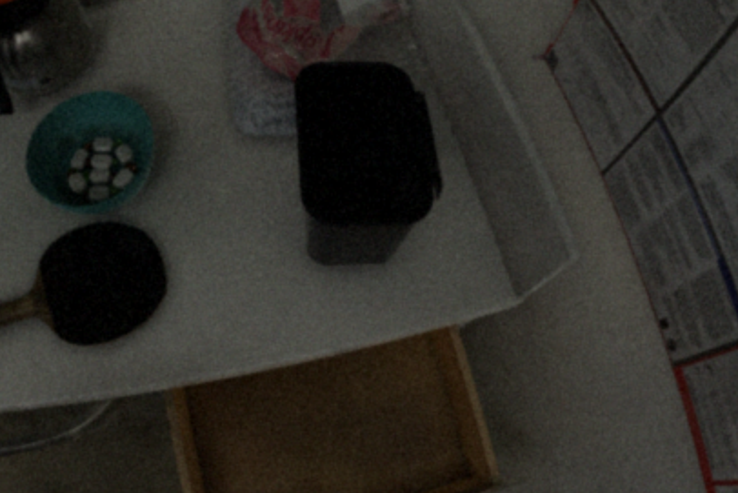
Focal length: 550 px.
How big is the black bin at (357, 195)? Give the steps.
True span ≈ 22.5 cm
Opposite edges: (363, 62), (376, 263)
Apparent span = √((376 - 363)² + (263 - 62)²) = 201 px
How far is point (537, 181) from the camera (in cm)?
54.1
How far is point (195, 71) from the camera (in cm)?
77.2
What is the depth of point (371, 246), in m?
0.572
